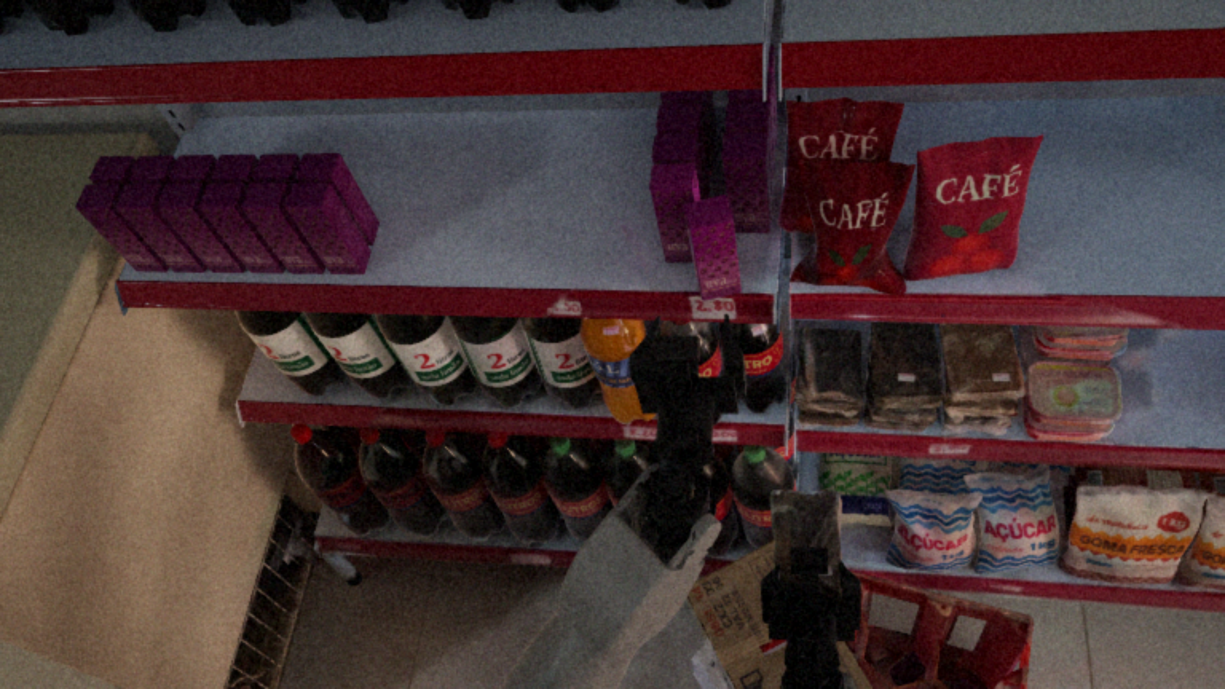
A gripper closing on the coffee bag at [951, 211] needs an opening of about 0.11 m.
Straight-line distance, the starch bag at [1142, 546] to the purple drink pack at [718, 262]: 0.88 m.
